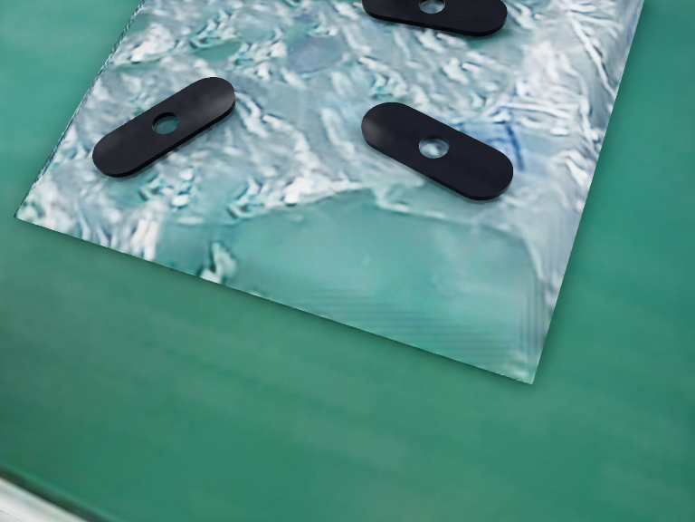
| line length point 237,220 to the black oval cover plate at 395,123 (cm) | 5 |
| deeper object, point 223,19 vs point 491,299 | point 223,19 |
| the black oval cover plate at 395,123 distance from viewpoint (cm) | 19 |
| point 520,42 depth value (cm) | 21 |
